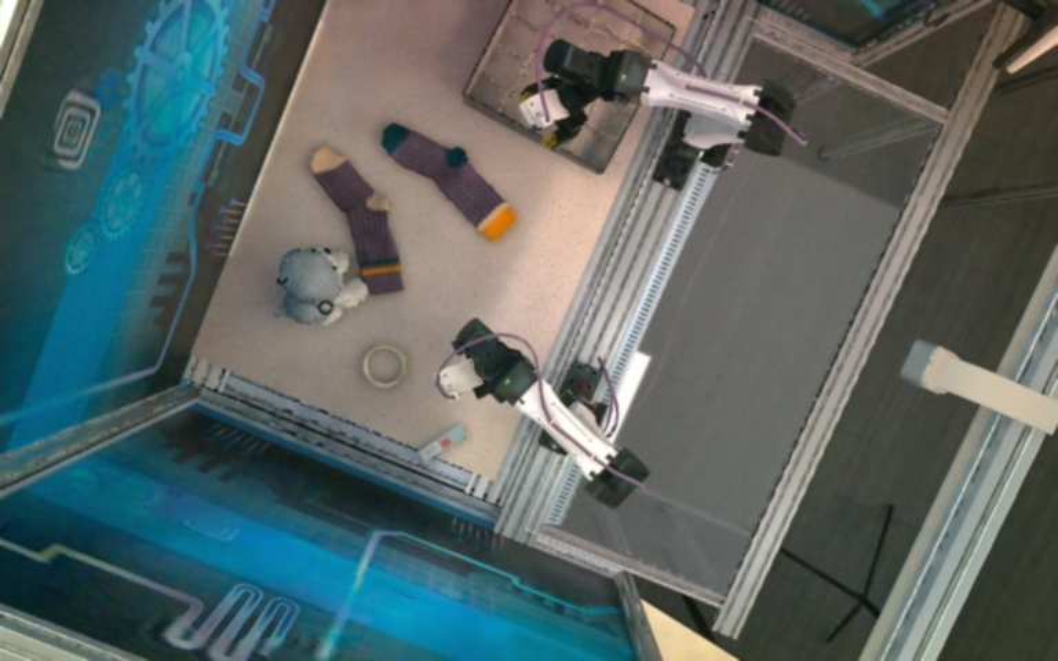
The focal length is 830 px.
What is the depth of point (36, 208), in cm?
100.5
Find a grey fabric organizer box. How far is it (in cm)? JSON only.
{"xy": [482, 109], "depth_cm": 165.5}
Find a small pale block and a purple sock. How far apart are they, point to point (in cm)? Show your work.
Small pale block: at (433, 450), depth ≈ 176.3 cm
Purple sock: at (449, 174), depth ≈ 170.7 cm
Gap across the image ≈ 58.2 cm
Depth gap = 176.3 − 170.7 = 5.6 cm
Straight-line distance = √(gap across the image² + depth gap²) = √(58.2² + 5.6²) = 58.5 cm
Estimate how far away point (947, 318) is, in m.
2.58
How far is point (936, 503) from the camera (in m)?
0.83
